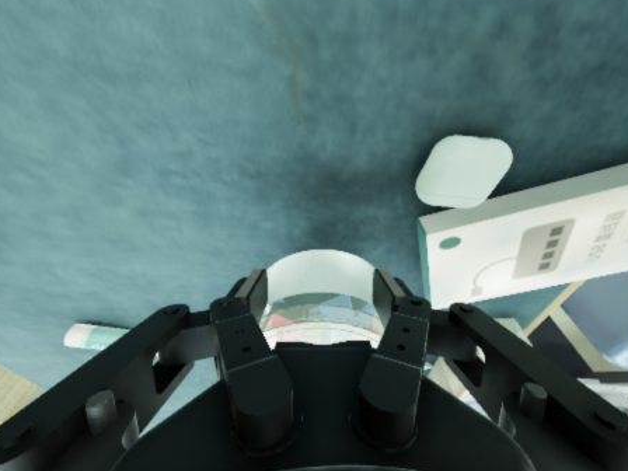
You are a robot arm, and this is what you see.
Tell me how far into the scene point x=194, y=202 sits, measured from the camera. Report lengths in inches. Approx. 8.1 inches.
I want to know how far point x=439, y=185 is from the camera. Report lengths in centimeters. Approx. 17.0 centimeters.
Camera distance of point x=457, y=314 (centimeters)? Approx. 9.8 centimeters.
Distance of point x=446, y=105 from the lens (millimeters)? Approx. 156 millimeters.
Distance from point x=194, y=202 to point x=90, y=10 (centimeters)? Approx. 11.5 centimeters.
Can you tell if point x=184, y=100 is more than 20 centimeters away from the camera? No.
